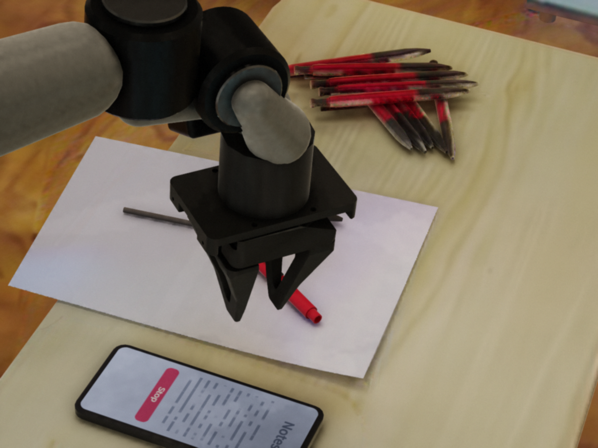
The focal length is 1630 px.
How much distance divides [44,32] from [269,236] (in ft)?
0.69

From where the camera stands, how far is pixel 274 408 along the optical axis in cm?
112.2

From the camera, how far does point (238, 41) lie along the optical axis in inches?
35.84

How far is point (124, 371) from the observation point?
3.745 ft

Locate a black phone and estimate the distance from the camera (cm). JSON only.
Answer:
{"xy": [164, 414], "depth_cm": 111.1}

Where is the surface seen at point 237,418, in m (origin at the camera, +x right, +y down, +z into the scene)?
(-0.042, 0.133, 1.113)

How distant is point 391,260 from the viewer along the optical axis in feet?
4.14

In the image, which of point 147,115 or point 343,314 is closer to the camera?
point 147,115

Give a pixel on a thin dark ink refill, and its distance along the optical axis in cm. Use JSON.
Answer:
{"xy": [179, 221], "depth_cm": 127.7}

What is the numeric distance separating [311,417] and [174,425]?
0.306 ft

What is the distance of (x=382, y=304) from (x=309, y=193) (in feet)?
0.75

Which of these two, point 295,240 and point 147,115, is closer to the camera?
point 147,115

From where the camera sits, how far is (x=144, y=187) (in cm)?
131.4

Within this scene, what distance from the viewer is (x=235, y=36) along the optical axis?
914mm

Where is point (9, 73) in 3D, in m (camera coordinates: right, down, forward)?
(-0.146, -0.076, 0.825)

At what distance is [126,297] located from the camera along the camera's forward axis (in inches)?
47.66

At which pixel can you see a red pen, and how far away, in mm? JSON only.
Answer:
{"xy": [298, 304], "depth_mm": 1203}

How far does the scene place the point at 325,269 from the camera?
125.0 centimetres

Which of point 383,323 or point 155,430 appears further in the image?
point 383,323

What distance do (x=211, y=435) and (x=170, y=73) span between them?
1.029 ft
